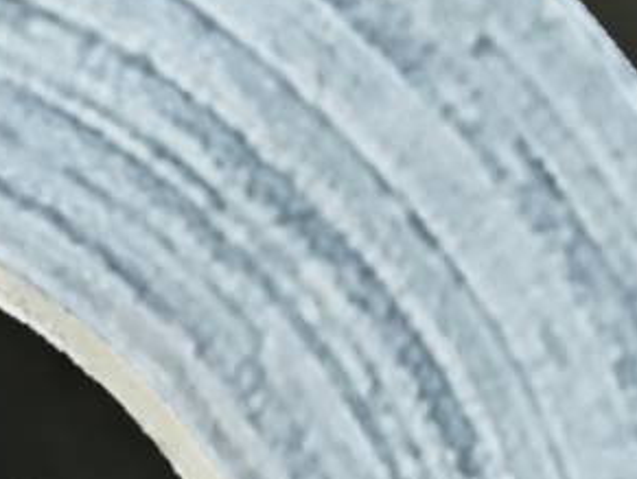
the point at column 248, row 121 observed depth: 9.0 centimeters
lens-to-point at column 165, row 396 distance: 9.3 centimeters
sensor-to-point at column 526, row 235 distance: 8.9 centimeters
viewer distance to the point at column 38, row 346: 14.4 centimeters
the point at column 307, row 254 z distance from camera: 9.1 centimeters
